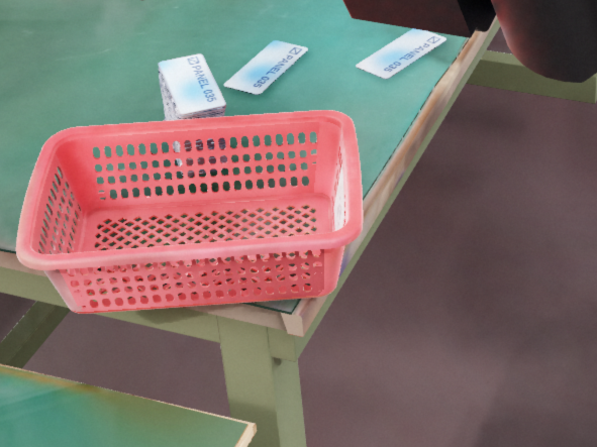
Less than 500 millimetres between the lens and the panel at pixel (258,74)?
no

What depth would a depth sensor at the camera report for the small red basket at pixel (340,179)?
993 millimetres

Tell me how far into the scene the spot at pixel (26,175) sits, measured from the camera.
1106 millimetres

